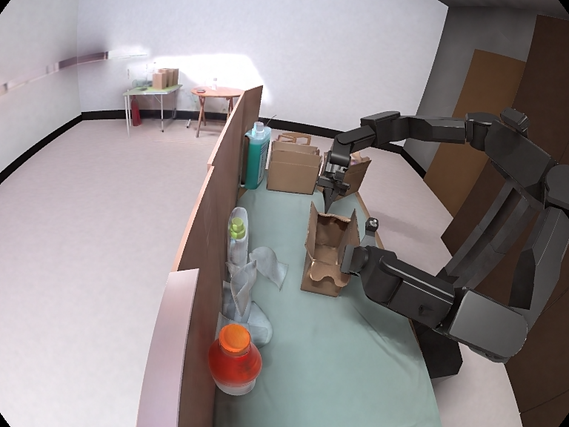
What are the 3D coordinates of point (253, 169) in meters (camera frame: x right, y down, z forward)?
(-0.131, -0.183, 0.978)

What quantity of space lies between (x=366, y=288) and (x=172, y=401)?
1.183 ft

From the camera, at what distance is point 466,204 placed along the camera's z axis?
169.0 cm

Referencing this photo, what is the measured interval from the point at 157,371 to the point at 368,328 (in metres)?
0.635

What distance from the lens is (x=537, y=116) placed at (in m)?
0.901

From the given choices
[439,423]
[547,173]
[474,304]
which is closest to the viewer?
[474,304]

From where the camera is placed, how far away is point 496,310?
0.824 ft

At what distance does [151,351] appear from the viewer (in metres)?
0.130

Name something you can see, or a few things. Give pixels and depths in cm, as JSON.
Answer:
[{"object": "teal detergent bottle", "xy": [252, 153], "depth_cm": 93.6}, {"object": "brown open cardboard box", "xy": [325, 267], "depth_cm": 59.6}, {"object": "translucent plastic sheet", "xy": [270, 262], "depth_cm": 69.1}, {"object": "backdrop panel", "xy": [167, 377], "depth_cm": 11.4}, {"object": "red plastic bottle", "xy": [226, 370], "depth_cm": 28.8}, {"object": "clear plastic sheet", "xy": [264, 333], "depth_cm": 55.7}]

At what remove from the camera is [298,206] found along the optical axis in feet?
3.310

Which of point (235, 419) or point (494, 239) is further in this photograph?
point (494, 239)

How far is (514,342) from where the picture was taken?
0.219 m

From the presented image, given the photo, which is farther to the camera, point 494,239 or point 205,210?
point 494,239

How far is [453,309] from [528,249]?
22.4 centimetres

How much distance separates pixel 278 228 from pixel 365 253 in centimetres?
48.3

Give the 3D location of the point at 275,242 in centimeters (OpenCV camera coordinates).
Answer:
(-2.9, 10.1, 82.2)

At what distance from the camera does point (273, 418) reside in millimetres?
391

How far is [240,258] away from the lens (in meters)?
0.638
